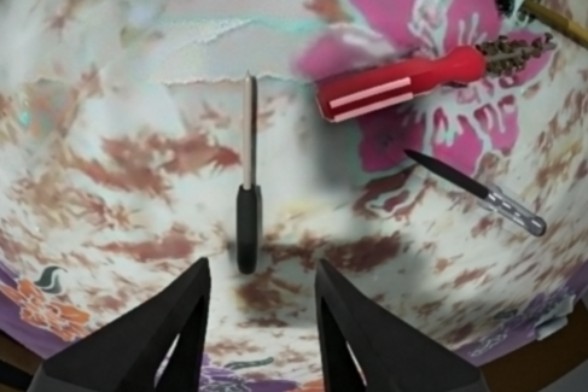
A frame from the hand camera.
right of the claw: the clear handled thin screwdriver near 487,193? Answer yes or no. yes
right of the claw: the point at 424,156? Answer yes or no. yes
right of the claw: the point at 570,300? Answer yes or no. yes
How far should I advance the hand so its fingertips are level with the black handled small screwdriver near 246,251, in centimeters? 1.2 cm
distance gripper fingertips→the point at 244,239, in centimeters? 1.5 cm
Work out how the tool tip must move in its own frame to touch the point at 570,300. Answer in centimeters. right by 39.5 cm / down by 14.0 cm / forward by 4.4 cm
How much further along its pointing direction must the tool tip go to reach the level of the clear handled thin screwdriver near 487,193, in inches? 0.4 in
